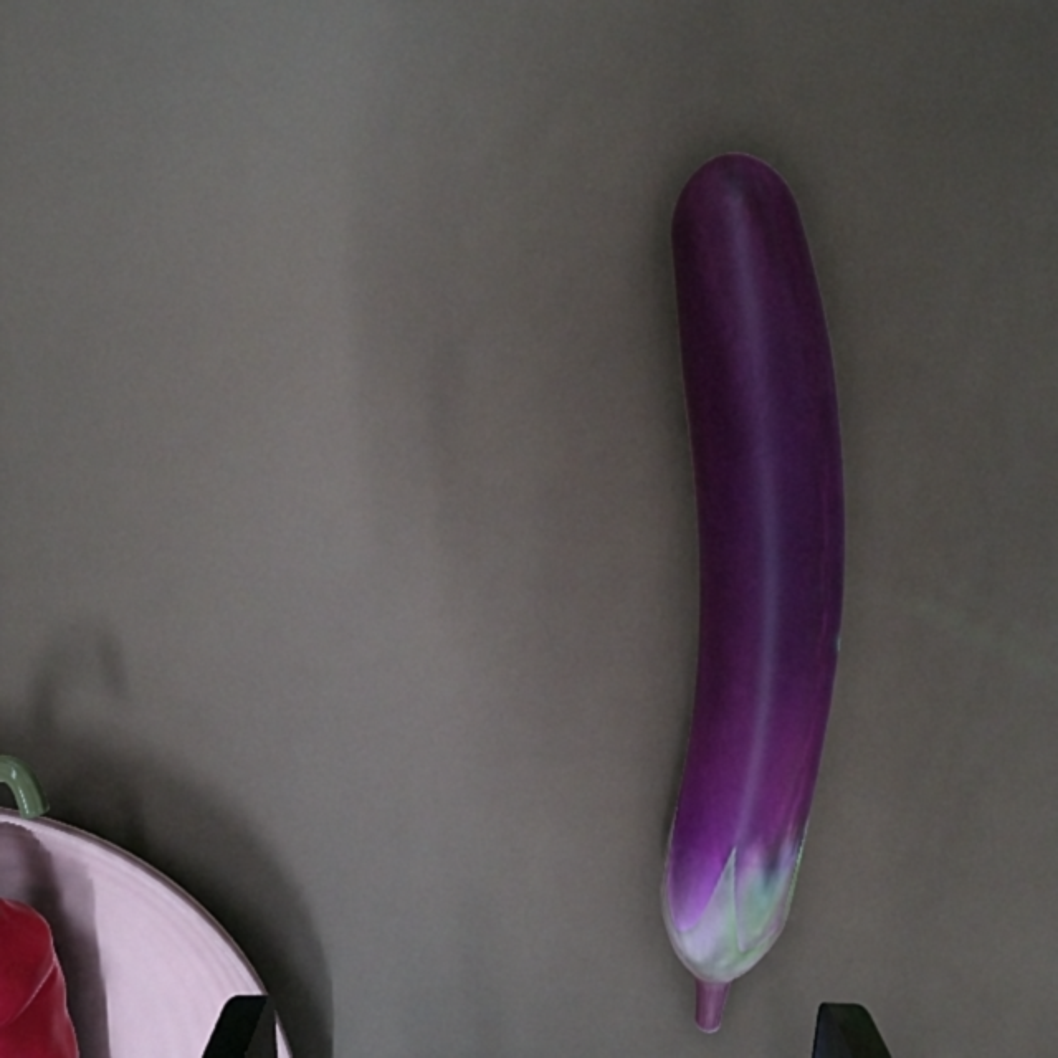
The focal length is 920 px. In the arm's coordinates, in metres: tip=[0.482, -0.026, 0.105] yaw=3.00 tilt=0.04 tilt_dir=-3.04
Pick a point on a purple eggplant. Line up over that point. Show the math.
Purple eggplant: at (736, 752)
Spot straight below the gripper: (519, 716)
Error right in the picture ≈ 0.057 m
Error up in the picture ≈ 0.003 m
Picture right, in the arm's axes = (cos(yaw), sin(yaw)) = (cos(3.00), sin(3.00)) = (-0.990, 0.141)
Picture up, in the arm's axes = (-sin(yaw), cos(yaw)) = (-0.141, -0.990)
Move = error right × picture right + error up × picture up = 0.057 × (-0.990, 0.141) + 0.003 × (-0.141, -0.990) = (-0.057, 0.005) m
Target = tip + move = (0.482, -0.026) + (-0.057, 0.005) = (0.425, -0.021) m
Distance to move = √((-0.057)² + 0.005²) = 0.057 m
Lined up to begin with (within 0.02 m)? 0.057 ≥ 0.02, so no
